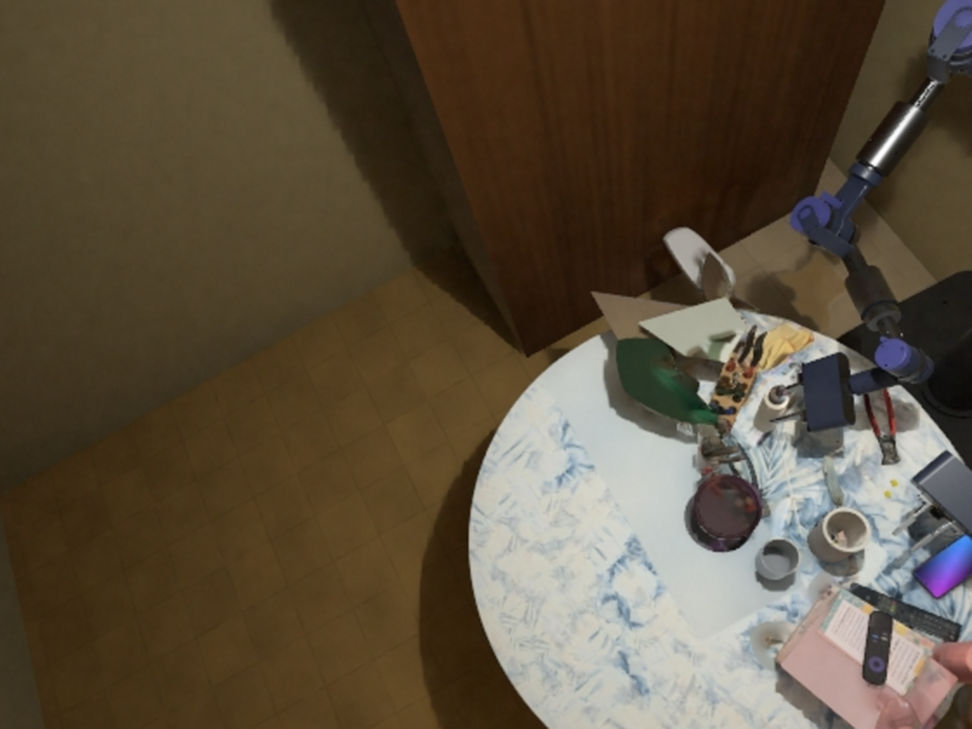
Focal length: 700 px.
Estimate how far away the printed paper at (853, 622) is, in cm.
143.8
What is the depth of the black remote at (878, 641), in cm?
135.2
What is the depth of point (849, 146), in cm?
258.7
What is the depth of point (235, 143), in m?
2.056
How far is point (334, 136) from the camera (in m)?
2.196
